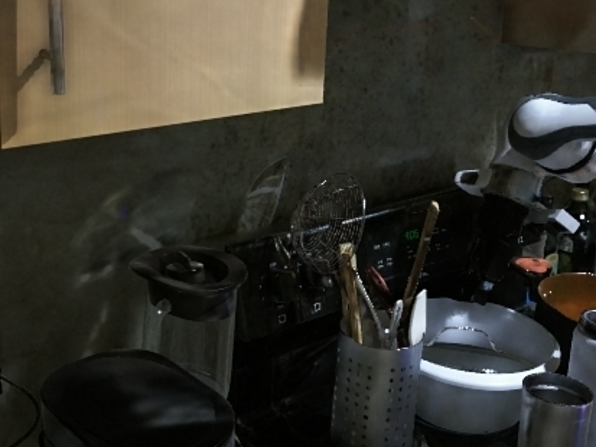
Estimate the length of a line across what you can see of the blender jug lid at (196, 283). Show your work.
True size ≈ 13.8 cm
Edges: (129, 270), (234, 291)
Apparent size = √((234 - 129)² + (291 - 270)²) = 107 px
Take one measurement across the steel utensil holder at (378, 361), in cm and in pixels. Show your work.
True size ≈ 11.6 cm
Edges: (333, 387), (416, 396)
Apparent size = √((416 - 333)² + (396 - 387)²) = 83 px
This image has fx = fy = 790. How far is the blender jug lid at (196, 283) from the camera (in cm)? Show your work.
Distance = focal length × true size / apparent size = 790 × 13.8 / 107 = 101.9 cm
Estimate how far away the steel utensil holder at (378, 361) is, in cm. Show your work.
Distance = focal length × true size / apparent size = 790 × 11.6 / 83 = 110.4 cm
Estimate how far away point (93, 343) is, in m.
1.169
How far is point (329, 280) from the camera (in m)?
1.207
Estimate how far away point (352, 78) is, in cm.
138.6
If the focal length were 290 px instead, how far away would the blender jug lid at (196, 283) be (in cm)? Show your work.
Distance = focal length × true size / apparent size = 290 × 13.8 / 107 = 37.4 cm
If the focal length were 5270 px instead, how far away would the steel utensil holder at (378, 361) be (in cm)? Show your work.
Distance = focal length × true size / apparent size = 5270 × 11.6 / 83 = 736.5 cm
